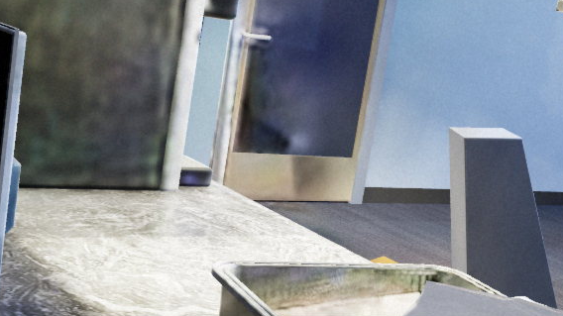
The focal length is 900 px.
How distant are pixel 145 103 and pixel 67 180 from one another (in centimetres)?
14.7

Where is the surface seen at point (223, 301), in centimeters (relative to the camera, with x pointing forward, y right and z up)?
(69.0, -4.5, -11.1)

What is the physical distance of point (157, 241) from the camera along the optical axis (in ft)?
3.337

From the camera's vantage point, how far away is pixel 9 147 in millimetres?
319

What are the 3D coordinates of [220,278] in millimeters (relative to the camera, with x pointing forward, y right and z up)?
(676, -46, -91)

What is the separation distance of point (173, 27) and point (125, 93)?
0.369 ft

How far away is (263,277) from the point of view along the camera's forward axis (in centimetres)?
72.2

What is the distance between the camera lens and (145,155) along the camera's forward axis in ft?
4.039

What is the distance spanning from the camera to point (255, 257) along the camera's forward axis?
1018mm

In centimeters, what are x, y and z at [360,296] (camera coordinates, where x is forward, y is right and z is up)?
(76.3, 6.6, -11.7)

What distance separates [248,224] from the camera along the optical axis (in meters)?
1.161

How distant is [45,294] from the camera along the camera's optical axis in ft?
2.604

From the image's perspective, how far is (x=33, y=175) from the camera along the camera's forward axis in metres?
1.150

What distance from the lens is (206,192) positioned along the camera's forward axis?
1305 millimetres

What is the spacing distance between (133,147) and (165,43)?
0.487 feet

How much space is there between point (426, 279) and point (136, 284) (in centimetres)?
27.6

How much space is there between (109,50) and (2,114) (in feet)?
2.832

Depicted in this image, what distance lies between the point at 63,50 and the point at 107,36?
6.2cm
